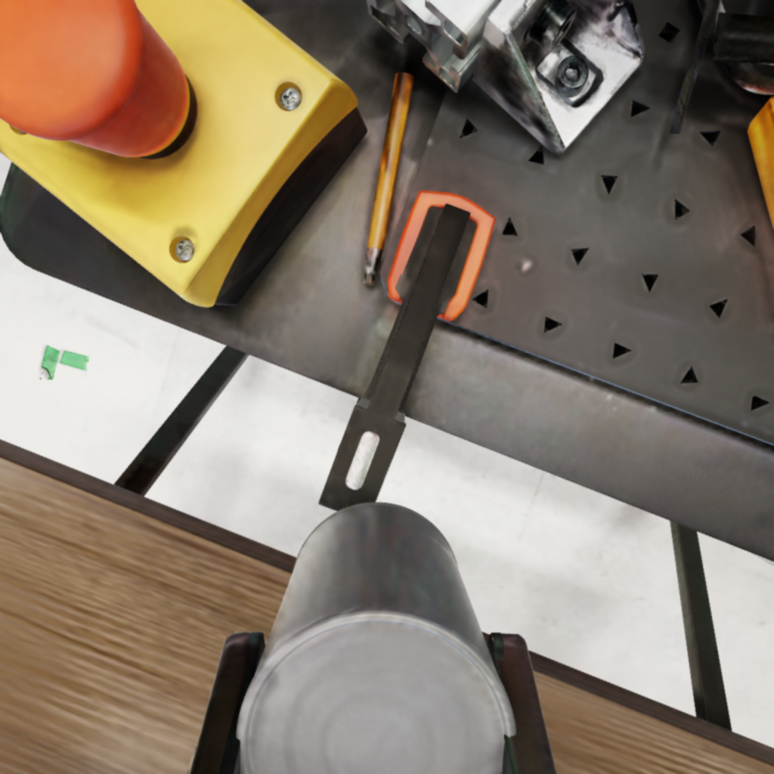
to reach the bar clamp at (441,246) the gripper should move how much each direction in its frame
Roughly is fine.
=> The move is 0.02 m right, 0.05 m up and 0.11 m forward.
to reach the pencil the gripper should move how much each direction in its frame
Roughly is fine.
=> The move is 0.00 m right, 0.06 m up and 0.14 m forward.
